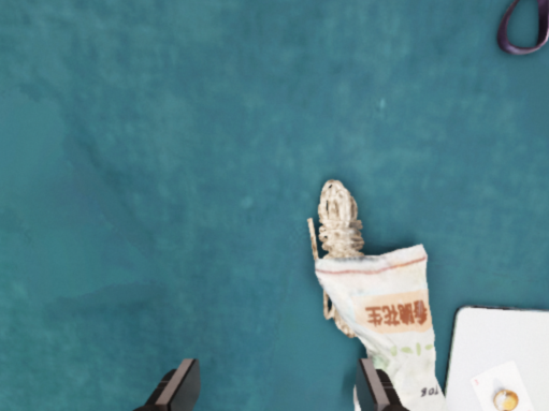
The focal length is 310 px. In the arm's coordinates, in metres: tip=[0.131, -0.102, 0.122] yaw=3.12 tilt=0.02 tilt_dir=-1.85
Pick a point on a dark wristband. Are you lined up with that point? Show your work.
Dark wristband: pixel (506, 46)
Spot straight below the gripper: (287, 275)
Gap right in the image: about 0.222 m
Gap up in the image: about 0.239 m
Image right, in the arm's axes = (cos(yaw), sin(yaw)) = (cos(3.12), sin(3.12)) = (-1.000, 0.022)
Image up, in the arm's axes = (-sin(yaw), cos(yaw)) = (-0.022, -1.000)
Move = gap right * image right + gap up * image up = 0.222 * (-1.000, 0.022) + 0.239 * (-0.022, -1.000) = (-0.227, -0.234) m
Target = tip + move = (0.131, -0.102) + (-0.227, -0.234) = (-0.096, -0.336) m
Length of the move = sqrt((-0.227)^2 + (-0.234)^2) = 0.326 m
Lined up (within 0.02 m)? 0.326 >= 0.02, so no
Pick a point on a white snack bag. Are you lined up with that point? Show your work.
White snack bag: pixel (351, 283)
Spot straight below the gripper: (287, 275)
Gap right in the image: about 0.066 m
Gap up in the image: about 0.004 m
Image right, in the arm's axes = (cos(yaw), sin(yaw)) = (cos(3.12), sin(3.12)) = (-1.000, 0.022)
Image up, in the arm's axes = (-sin(yaw), cos(yaw)) = (-0.022, -1.000)
Move = gap right * image right + gap up * image up = 0.066 * (-1.000, 0.022) + 0.004 * (-0.022, -1.000) = (-0.066, -0.003) m
Target = tip + move = (0.131, -0.102) + (-0.066, -0.003) = (0.065, -0.105) m
Length of the move = sqrt((-0.066)^2 + (-0.003)^2) = 0.066 m
Lined up (within 0.02 m)? 0.066 >= 0.02, so no
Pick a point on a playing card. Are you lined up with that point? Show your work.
Playing card: pixel (487, 390)
Spot straight below the gripper: (287, 275)
Gap right in the image: about 0.245 m
Gap up in the image: about -0.147 m
Image right, in the arm's axes = (cos(yaw), sin(yaw)) = (cos(3.12), sin(3.12)) = (-1.000, 0.022)
Image up, in the arm's axes = (-sin(yaw), cos(yaw)) = (-0.022, -1.000)
Move = gap right * image right + gap up * image up = 0.245 * (-1.000, 0.022) + (-0.147) * (-0.022, -1.000) = (-0.242, 0.152) m
Target = tip + move = (0.131, -0.102) + (-0.242, 0.152) = (-0.111, 0.050) m
Length of the move = sqrt((-0.242)^2 + 0.152^2) = 0.286 m
Lined up (within 0.02 m)? 0.286 >= 0.02, so no
